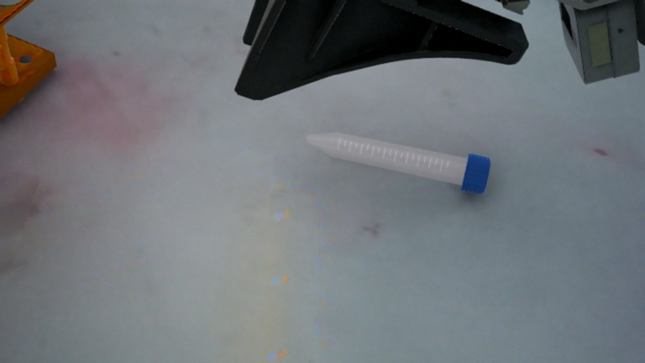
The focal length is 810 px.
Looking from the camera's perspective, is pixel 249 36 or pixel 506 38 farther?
pixel 249 36

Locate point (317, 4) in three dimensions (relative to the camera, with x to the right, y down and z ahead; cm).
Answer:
(-0.2, -7.2, 32.6)

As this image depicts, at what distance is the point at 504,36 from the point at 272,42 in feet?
0.312

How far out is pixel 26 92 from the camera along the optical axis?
1.523 feet

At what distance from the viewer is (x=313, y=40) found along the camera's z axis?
335 millimetres

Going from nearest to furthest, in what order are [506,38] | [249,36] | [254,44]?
[506,38] < [254,44] < [249,36]

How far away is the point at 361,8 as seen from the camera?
1.073 feet

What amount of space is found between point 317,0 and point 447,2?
52 millimetres

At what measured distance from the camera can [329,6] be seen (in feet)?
1.062

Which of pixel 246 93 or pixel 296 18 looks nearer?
pixel 296 18

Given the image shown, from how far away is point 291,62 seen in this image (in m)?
0.345

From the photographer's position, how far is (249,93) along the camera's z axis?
357 mm

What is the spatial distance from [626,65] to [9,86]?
326mm

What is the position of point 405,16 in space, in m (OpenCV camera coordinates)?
(0.034, -0.067, 0.329)

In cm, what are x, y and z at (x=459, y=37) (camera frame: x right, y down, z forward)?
(5.6, -5.9, 33.0)

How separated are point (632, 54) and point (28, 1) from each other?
1.012 feet

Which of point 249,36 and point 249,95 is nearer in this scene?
point 249,95

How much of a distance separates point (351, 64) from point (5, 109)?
0.728 feet

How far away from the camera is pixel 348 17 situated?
1.082 feet

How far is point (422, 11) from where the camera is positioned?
308mm

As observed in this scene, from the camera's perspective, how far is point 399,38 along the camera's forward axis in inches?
13.21

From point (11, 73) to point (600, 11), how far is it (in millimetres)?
312

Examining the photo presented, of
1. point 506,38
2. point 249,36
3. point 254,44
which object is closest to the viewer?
point 506,38
